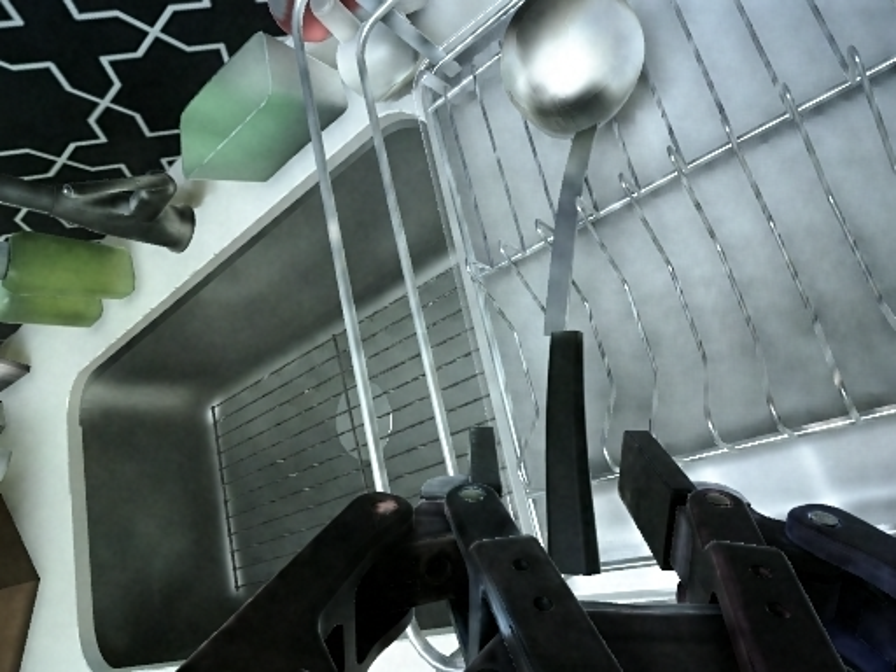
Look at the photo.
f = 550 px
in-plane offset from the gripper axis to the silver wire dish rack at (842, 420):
right: 131 mm; down: 13 mm
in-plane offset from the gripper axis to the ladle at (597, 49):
right: 40 mm; up: 150 mm
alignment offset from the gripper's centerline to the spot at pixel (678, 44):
right: 94 mm; up: 162 mm
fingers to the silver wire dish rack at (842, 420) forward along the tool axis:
67 mm
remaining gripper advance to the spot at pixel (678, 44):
194 mm
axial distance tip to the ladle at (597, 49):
155 mm
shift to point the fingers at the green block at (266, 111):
left: 191 mm; up: 149 mm
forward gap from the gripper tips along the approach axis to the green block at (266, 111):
329 mm
